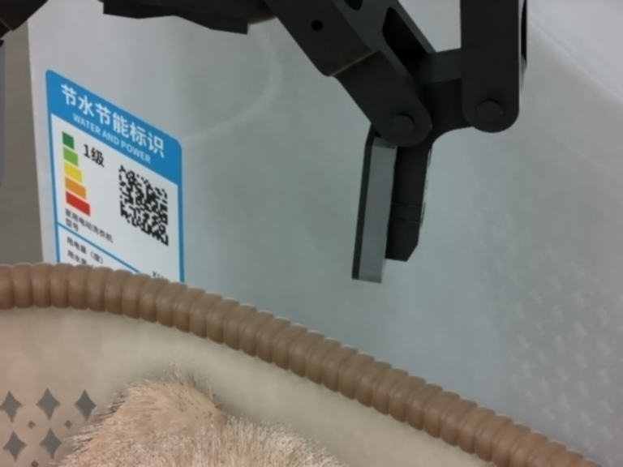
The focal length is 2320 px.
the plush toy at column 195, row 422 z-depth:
667 millimeters
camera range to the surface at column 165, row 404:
673 millimeters
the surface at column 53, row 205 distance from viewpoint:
844 millimeters
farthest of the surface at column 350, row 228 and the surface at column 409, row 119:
the surface at column 350, row 228
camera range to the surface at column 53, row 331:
694 millimeters
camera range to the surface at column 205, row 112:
758 millimeters
